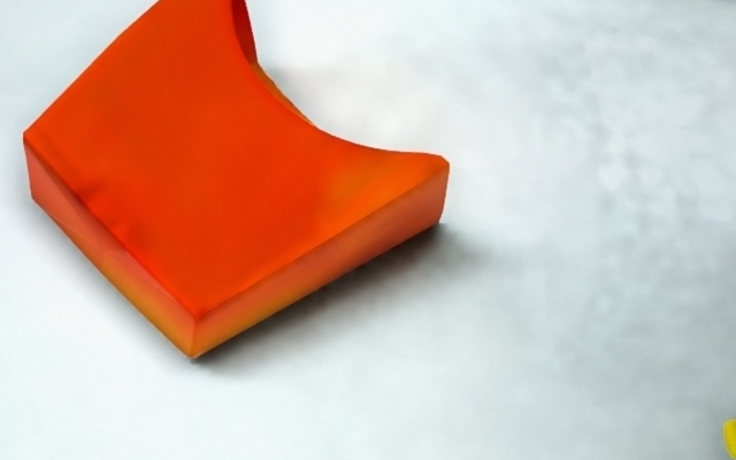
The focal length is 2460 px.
depth of point 268,450
(in cm) A rough figure will do. Spell it out.
Answer: Fifty-four centimetres
What depth does the camera see point 303,60 at? (in cm) A rough figure will do. Spell it out.
Answer: Fifty-nine centimetres
If I'm looking through this camera, how far away is point 653,56? (in cm) A rough figure will do. Spell it out.
Answer: Sixty centimetres
What is the true 3D distance from point 698,344 to point 605,137? (in cm) A rough figure will do. Spell it out.
Answer: Six centimetres
Let me know the depth of point 459,375. (in cm) A rough figure will do. Spell it out.
Answer: Fifty-five centimetres
Report the depth value at point 698,344. (in cm) A rough figure will do. Spell it out.
Answer: Fifty-six centimetres
